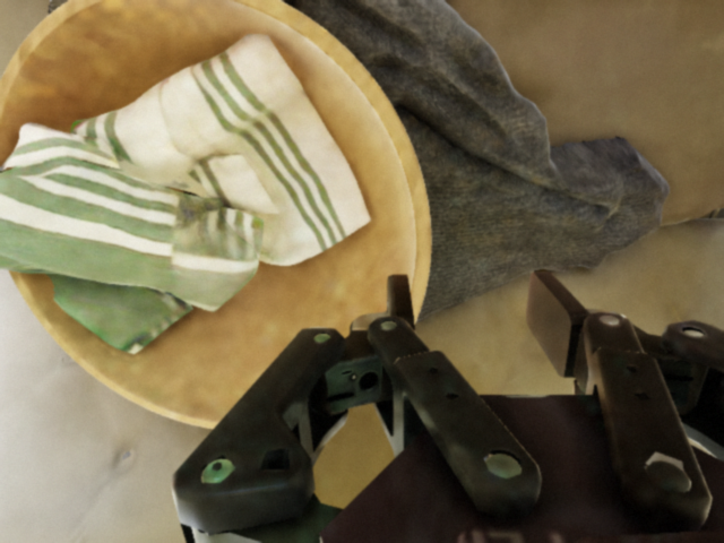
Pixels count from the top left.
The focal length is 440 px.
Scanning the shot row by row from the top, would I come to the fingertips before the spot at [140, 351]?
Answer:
yes
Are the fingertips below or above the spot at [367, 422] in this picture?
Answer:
above
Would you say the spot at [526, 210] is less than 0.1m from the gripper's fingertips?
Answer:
no
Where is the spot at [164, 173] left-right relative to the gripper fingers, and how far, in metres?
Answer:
left: 0.177m
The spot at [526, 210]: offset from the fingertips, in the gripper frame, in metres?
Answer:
right: 0.089m / down: 0.021m / forward: 0.211m
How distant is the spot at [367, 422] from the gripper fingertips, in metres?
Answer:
0.272m
